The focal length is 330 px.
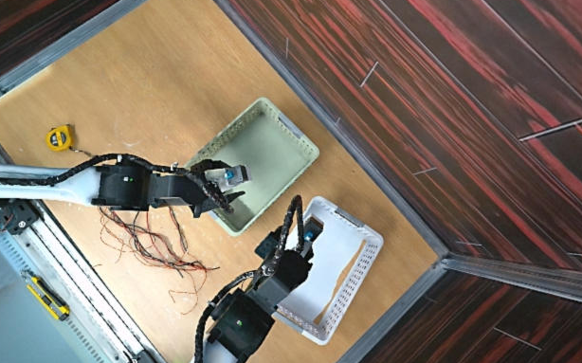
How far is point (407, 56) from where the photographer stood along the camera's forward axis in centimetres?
49.4

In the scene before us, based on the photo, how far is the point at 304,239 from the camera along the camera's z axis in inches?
22.64

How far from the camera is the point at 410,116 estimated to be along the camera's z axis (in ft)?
1.972

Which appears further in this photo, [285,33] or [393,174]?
[393,174]

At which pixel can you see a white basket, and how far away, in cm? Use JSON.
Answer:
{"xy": [336, 255], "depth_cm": 88.6}

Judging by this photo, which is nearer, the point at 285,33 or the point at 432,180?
the point at 432,180

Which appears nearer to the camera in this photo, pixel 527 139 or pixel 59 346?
pixel 527 139

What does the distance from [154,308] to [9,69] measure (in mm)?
775

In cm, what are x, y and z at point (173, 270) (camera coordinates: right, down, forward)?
(-29.6, 22.5, 85.2)

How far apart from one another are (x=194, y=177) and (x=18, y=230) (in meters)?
0.607

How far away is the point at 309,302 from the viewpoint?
0.866 metres

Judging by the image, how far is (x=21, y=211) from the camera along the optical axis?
0.817 meters

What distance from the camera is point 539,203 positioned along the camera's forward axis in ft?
1.643

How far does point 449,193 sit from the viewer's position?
69.9cm

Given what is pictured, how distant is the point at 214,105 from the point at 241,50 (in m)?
0.183

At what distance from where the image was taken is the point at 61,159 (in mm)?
866

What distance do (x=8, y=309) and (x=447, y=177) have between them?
104.4 centimetres

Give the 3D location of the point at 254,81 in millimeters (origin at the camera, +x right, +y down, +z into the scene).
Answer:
(-103, -290, 933)
